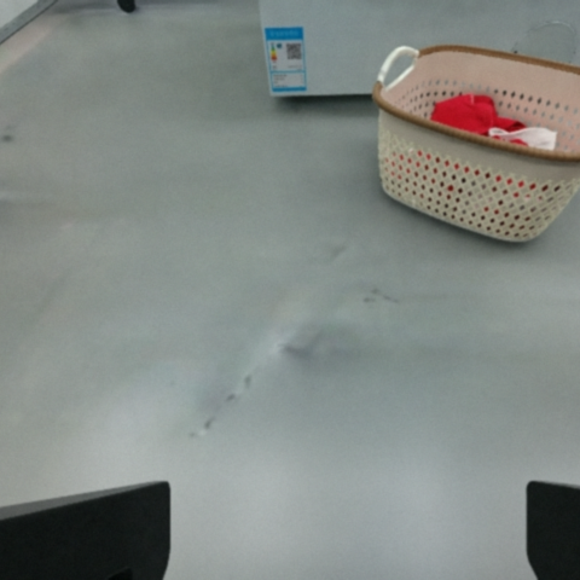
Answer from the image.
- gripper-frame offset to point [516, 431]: right: 19.2 cm, down: 9.6 cm, forward: 30.9 cm
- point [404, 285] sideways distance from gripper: right: 11.0 cm
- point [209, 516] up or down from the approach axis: down
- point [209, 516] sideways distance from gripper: left: 9.8 cm
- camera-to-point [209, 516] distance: 34.4 cm
